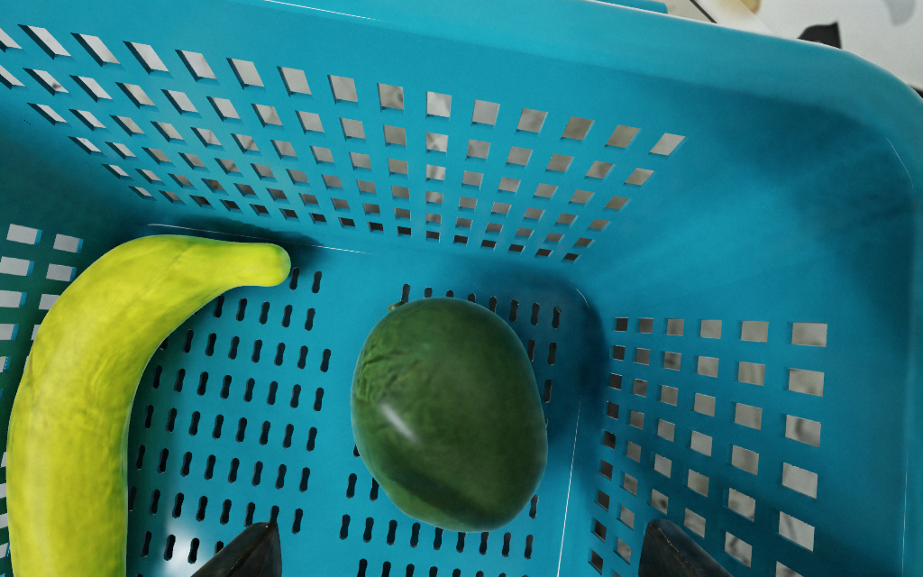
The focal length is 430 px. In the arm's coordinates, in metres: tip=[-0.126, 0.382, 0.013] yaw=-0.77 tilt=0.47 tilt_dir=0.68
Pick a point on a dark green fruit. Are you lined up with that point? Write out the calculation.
Dark green fruit: pixel (419, 437)
Where the gripper would land: (453, 492)
Error right in the picture ≈ -0.010 m
Error up in the picture ≈ 0.017 m
Picture right, in the arm's axes = (cos(yaw), sin(yaw)) = (cos(-0.77), sin(-0.77)) = (0.718, -0.696)
Picture up, in the arm's axes = (-sin(yaw), cos(yaw)) = (0.696, 0.718)
Move = error right · picture right + error up · picture up = -0.010 · (0.718, -0.696) + 0.017 · (0.696, 0.718) = (0.005, 0.019) m
New position = tip + move = (-0.126, 0.382) + (0.005, 0.019) = (-0.121, 0.401) m
Distance to move = √(0.005² + 0.019²) = 0.01965 m
Lined up (within 0.02 m)? 0.01965 < 0.02, so yes
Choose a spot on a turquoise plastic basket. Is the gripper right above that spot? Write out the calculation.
Turquoise plastic basket: pixel (830, 185)
Where the gripper would land: (453, 492)
Error right in the picture ≈ 0.078 m
Error up in the picture ≈ 0.077 m
Picture right, in the arm's axes = (cos(yaw), sin(yaw)) = (cos(-0.77), sin(-0.77)) = (0.718, -0.696)
Picture up, in the arm's axes = (-sin(yaw), cos(yaw)) = (0.696, 0.718)
Move = error right · picture right + error up · picture up = 0.078 · (0.718, -0.696) + 0.077 · (0.696, 0.718) = (0.110, 0.001) m
New position = tip + move = (-0.126, 0.382) + (0.110, 0.001) = (-0.016, 0.383) m
Distance to move = √(0.110² + 0.001²) = 0.110 m
Lined up (within 0.02 m)? 0.110 ≥ 0.02, so no
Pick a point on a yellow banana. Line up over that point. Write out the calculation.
Yellow banana: pixel (83, 499)
Where the gripper would land: (453, 492)
Error right in the picture ≈ -0.118 m
Error up in the picture ≈ -0.010 m
Picture right, in the arm's axes = (cos(yaw), sin(yaw)) = (cos(-0.77), sin(-0.77)) = (0.718, -0.696)
Picture up, in the arm's axes = (-sin(yaw), cos(yaw)) = (0.696, 0.718)
Move = error right · picture right + error up · picture up = -0.118 · (0.718, -0.696) + (-0.010) · (0.696, 0.718) = (-0.092, 0.075) m
New position = tip + move = (-0.126, 0.382) + (-0.092, 0.075) = (-0.218, 0.457) m
Distance to move = √((-0.092)² + 0.075²) = 0.119 m
Lined up before the move (within 0.02 m)? 0.119 ≥ 0.02, so no
